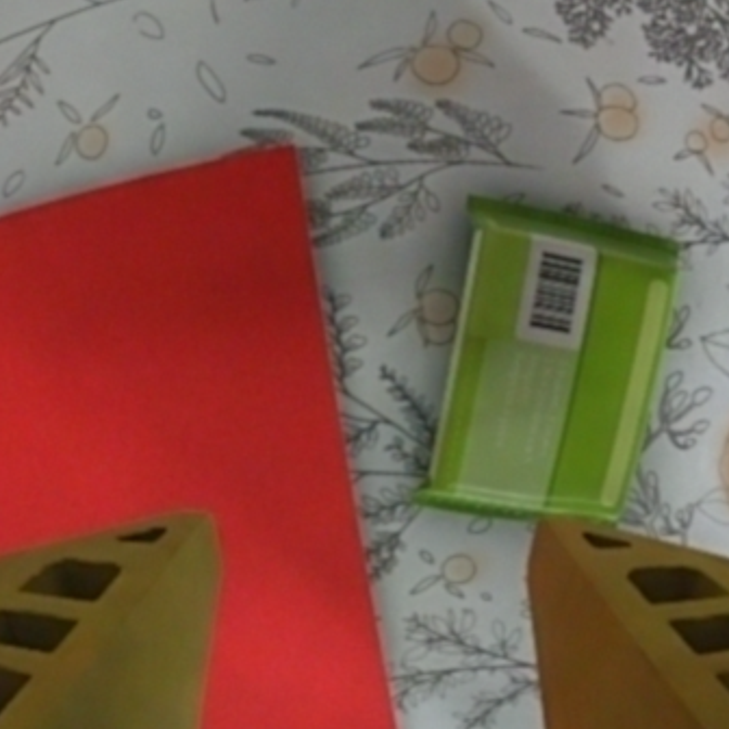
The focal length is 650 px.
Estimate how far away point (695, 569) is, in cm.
7.1
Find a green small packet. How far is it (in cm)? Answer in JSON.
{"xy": [563, 385], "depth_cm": 14.2}
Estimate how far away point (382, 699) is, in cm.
17.3
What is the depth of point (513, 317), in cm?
14.0
